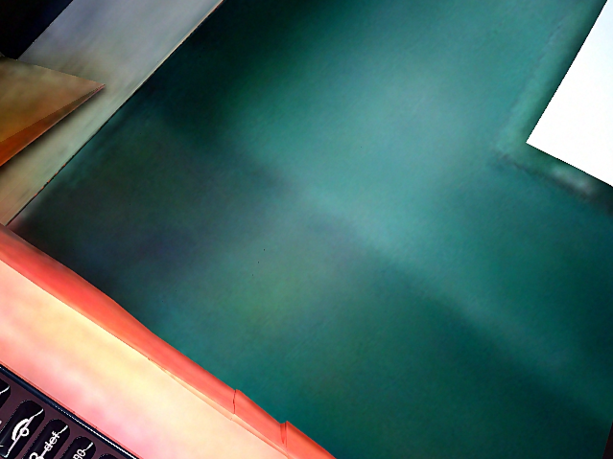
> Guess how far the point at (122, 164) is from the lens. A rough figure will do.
30 cm
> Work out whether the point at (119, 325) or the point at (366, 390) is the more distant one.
The point at (366, 390)
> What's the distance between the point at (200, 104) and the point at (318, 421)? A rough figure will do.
13 cm
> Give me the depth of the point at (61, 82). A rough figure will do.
28 cm
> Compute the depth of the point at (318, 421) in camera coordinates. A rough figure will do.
31 cm
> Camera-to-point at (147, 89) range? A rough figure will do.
30 cm
